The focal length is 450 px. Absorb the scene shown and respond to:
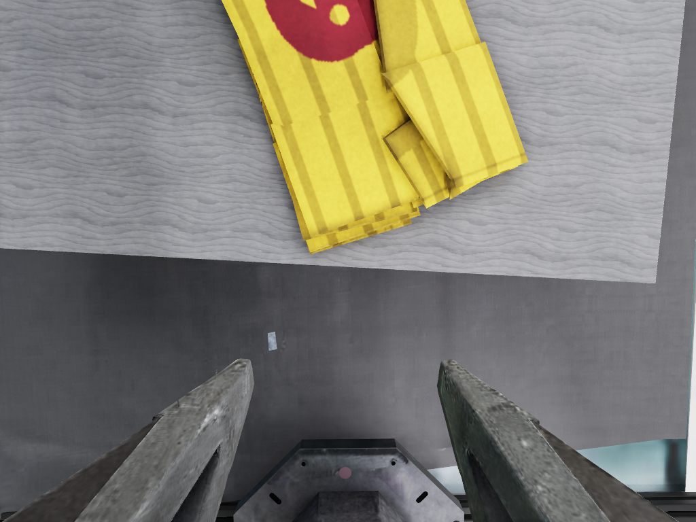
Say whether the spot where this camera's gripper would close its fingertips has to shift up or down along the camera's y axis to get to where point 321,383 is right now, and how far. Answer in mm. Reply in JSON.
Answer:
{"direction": "down", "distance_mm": 86}

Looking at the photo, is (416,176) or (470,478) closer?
(470,478)

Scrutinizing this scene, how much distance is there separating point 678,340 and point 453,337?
0.214 m

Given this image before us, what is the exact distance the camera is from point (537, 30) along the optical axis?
0.310 m

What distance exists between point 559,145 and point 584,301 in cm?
17.8

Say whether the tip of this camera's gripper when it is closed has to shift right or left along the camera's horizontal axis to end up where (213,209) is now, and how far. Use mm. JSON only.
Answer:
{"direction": "left", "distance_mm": 95}

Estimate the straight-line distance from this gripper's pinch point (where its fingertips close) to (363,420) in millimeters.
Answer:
329

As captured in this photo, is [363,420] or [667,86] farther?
[363,420]

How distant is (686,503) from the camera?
42.0 centimetres

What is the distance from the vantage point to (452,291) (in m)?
0.424

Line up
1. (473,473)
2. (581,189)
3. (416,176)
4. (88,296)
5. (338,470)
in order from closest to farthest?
(473,473) → (416,176) → (581,189) → (338,470) → (88,296)

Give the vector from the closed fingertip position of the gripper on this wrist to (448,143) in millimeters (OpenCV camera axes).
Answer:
(66, -107, 163)

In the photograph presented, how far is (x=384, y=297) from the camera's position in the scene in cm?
42.4

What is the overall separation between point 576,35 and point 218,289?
0.353 metres

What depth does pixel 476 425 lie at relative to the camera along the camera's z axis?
9.7cm

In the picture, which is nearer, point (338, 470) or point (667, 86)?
point (667, 86)

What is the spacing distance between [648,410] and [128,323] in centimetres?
50.5

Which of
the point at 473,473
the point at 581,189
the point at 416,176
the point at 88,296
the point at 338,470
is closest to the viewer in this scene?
the point at 473,473

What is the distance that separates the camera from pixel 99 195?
0.318 m

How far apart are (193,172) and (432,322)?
249 mm

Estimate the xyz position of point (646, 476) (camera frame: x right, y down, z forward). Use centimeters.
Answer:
(29.1, 21.0, 43.8)

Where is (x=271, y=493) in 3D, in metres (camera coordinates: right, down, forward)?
(-0.067, 0.204, 0.395)

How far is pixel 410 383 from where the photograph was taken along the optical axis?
0.430m

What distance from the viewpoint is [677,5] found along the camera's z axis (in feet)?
1.012

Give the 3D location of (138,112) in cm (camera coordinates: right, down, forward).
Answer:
(-14.6, -10.4, 31.4)

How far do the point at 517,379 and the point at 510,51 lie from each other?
0.946 feet

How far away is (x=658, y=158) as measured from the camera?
31.6 centimetres
